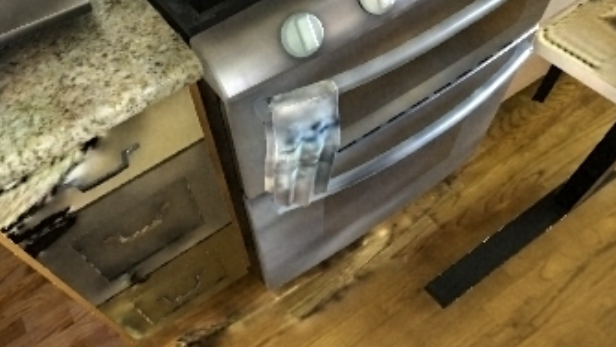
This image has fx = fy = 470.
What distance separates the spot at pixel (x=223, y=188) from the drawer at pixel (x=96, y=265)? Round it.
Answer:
Roughly 28 cm in a straight line.
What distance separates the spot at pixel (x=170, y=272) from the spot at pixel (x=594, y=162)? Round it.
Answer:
Roughly 103 cm in a straight line.
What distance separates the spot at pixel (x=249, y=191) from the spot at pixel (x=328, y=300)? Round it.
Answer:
Roughly 64 cm in a straight line.
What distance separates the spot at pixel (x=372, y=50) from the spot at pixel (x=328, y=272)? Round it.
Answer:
Roughly 82 cm in a straight line.
